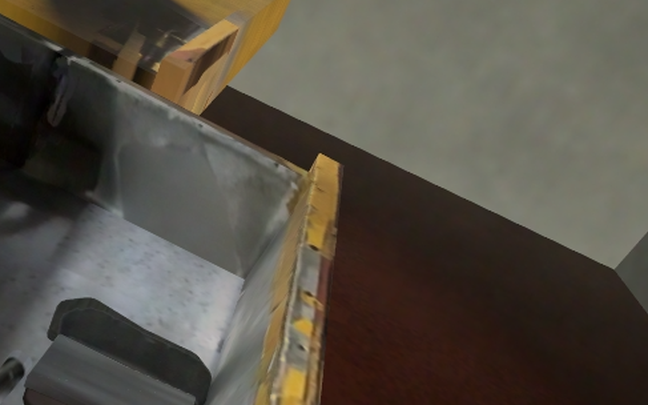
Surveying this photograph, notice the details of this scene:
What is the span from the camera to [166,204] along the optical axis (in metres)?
0.40

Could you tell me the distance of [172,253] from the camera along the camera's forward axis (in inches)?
15.65

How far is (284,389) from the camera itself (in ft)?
0.70

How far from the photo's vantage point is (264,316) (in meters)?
0.29

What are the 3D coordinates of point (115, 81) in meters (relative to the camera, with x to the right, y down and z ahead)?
(-0.117, -0.066, 0.373)

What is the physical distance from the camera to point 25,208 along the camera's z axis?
14.20 inches

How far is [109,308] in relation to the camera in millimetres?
312

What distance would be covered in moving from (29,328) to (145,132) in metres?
0.14

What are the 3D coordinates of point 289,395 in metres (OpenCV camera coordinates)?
(-0.012, 0.062, 0.214)

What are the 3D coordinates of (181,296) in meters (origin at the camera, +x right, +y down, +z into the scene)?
(-0.080, 0.052, 0.365)

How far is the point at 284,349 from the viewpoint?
0.768 ft

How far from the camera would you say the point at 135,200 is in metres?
0.40

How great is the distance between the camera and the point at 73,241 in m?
0.36
